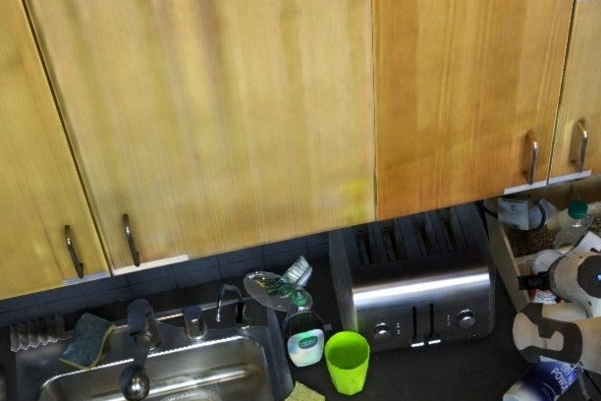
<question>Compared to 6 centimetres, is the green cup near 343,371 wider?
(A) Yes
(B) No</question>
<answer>(A) Yes</answer>
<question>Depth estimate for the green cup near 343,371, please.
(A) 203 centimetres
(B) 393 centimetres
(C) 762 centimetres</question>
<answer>(A) 203 centimetres</answer>
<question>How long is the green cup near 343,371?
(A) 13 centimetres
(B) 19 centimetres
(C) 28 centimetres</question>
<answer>(A) 13 centimetres</answer>
